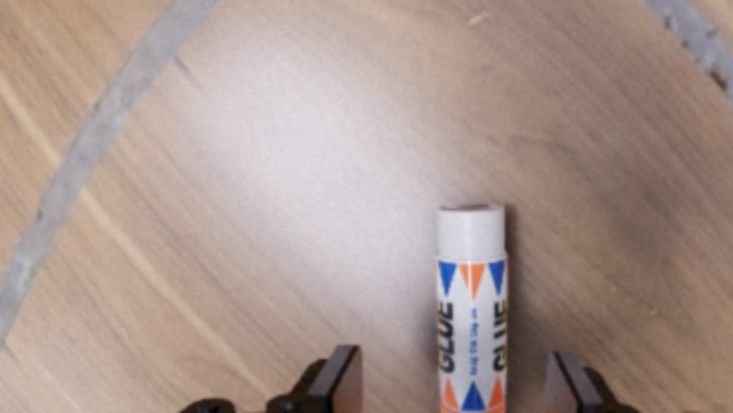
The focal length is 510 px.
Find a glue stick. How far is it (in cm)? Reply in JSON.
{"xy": [467, 347], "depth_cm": 18.7}
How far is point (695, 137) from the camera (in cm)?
19.1
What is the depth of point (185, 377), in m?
0.226
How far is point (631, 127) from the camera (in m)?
0.191
